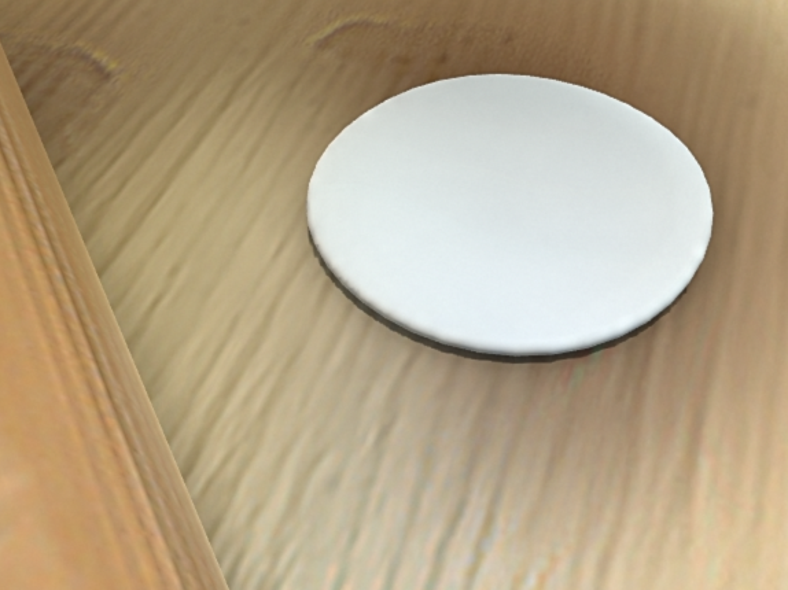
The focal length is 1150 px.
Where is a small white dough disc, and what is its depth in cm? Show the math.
Pixel: (542, 192)
Edges: (307, 192), (710, 237)
Apparent size = sqrt((710 - 307)^2 + (237 - 192)^2) = 406 px
Actual size ≈ 5.0 cm
Depth = focal length * actual size / apparent size = 1150 * 5.0 / 406 = 14.2 cm
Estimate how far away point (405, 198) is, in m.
0.14
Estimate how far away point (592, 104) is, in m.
0.15
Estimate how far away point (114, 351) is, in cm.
9.8
